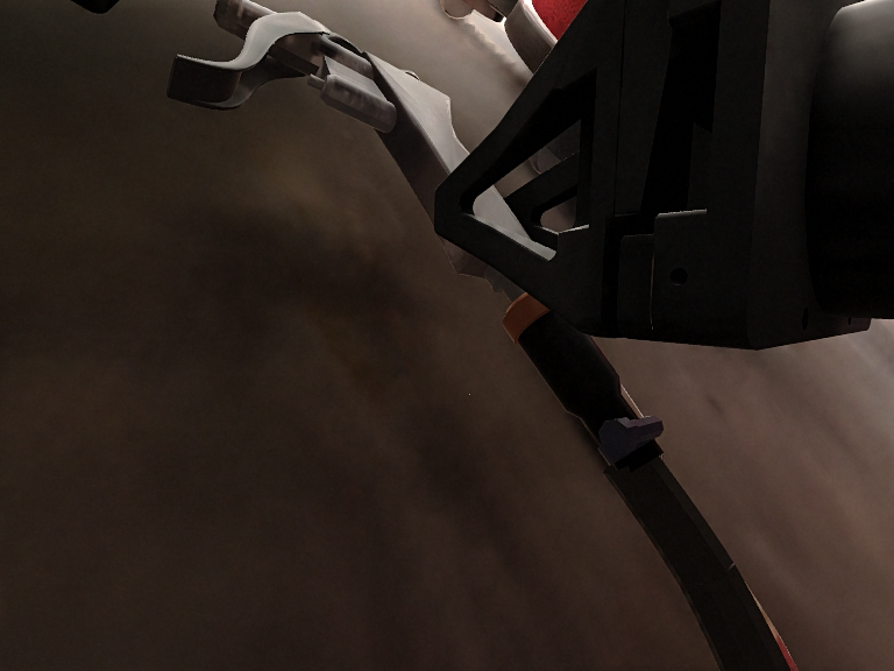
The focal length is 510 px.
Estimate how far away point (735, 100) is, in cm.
6.7
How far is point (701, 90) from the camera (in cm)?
10.1
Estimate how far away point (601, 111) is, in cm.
9.6
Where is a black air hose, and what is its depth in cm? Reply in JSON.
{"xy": [750, 638], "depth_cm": 11.9}
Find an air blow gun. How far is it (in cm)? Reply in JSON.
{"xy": [345, 78], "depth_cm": 17.5}
